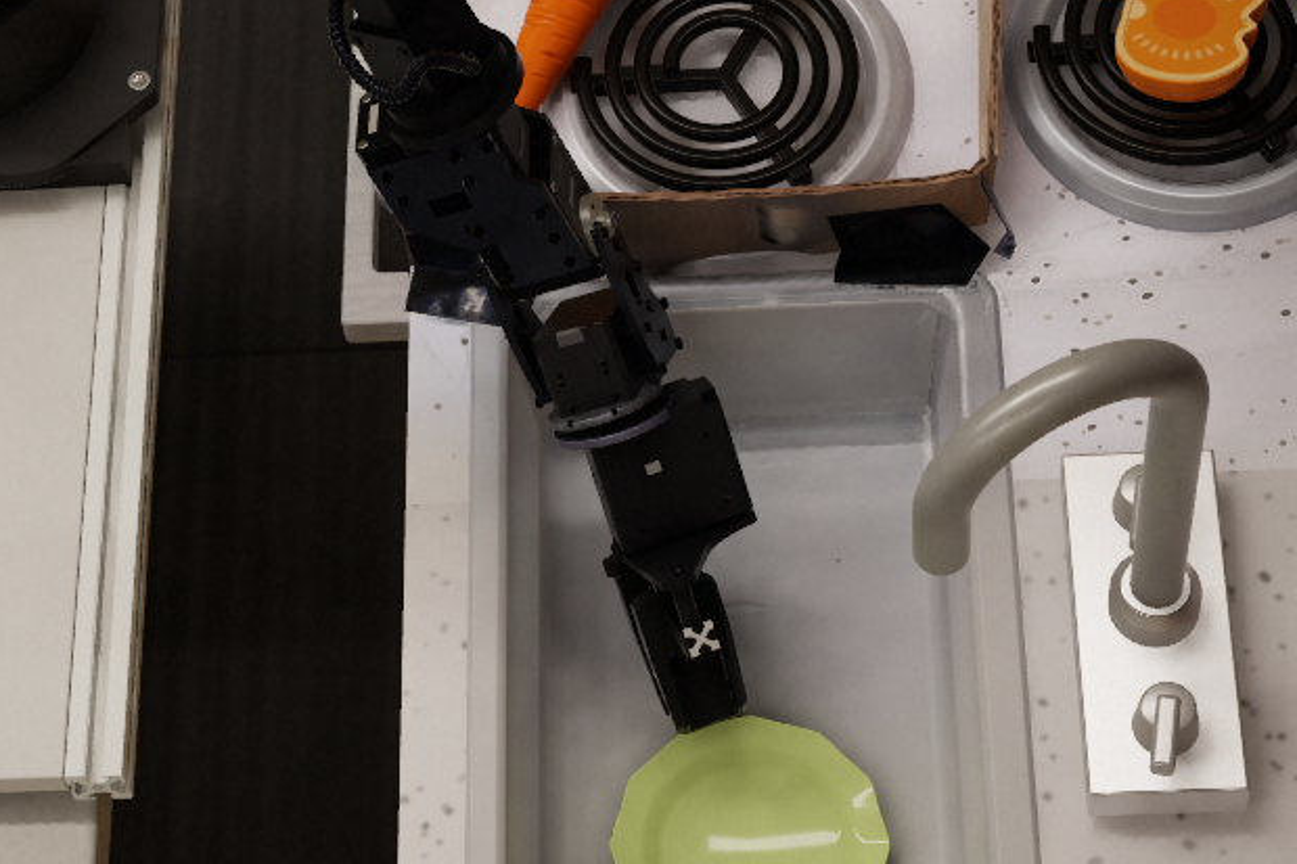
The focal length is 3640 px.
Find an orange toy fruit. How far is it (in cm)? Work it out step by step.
Location: (1174, 21)
Endpoints: (1123, 4), (1252, 48)
Apparent size = sqrt((1252 - 1123)^2 + (48 - 4)^2) = 136 px
Actual size: about 4.8 cm
Depth = focal length * actual size / apparent size = 3640 * 4.8 / 136 = 128.5 cm
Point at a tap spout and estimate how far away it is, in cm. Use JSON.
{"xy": [1176, 375], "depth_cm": 104.7}
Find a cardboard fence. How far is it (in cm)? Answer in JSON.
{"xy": [724, 220], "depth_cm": 128.0}
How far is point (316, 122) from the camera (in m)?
2.028
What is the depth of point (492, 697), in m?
1.222
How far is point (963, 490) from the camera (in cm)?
104.2
